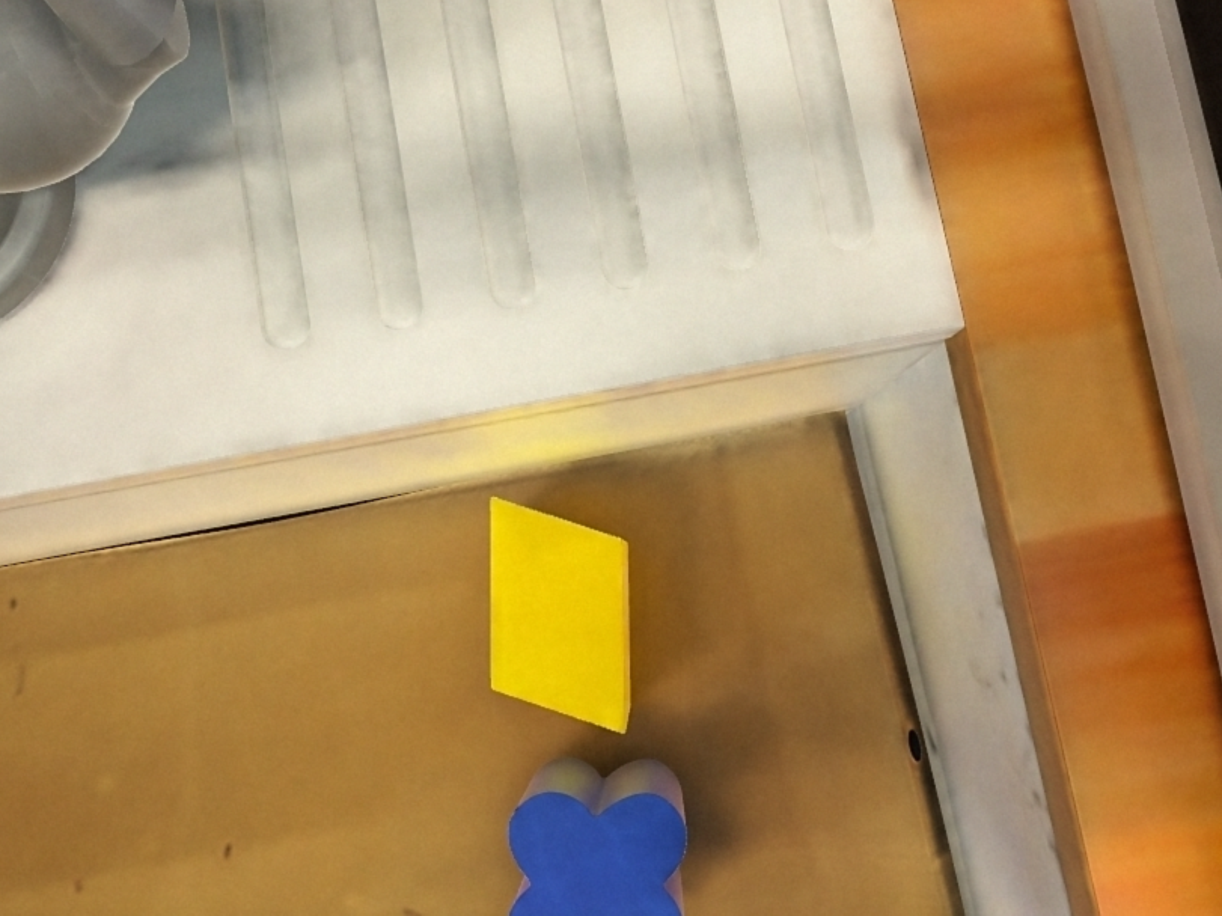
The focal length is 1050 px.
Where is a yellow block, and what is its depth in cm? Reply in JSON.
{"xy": [534, 606], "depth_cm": 21.3}
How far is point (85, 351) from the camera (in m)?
0.17
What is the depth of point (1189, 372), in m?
0.15
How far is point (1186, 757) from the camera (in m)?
0.16
